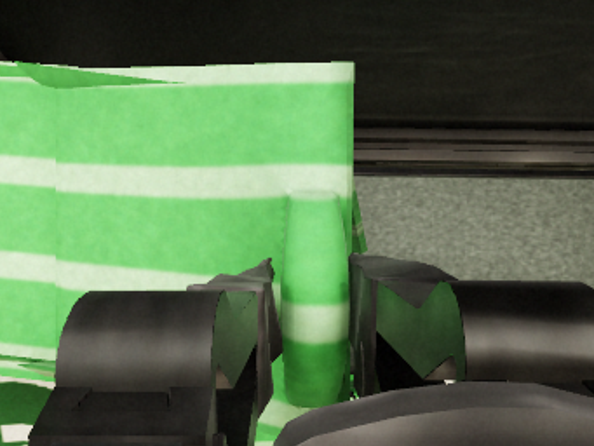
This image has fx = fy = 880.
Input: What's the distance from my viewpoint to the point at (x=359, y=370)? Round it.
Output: about 0.16 m
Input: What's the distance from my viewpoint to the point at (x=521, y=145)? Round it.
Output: about 0.53 m
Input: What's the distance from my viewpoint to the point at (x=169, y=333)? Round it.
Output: about 0.11 m
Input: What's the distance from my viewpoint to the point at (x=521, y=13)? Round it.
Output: about 0.35 m
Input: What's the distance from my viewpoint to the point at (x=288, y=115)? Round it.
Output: about 0.19 m
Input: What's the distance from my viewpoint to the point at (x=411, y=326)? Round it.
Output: about 0.13 m
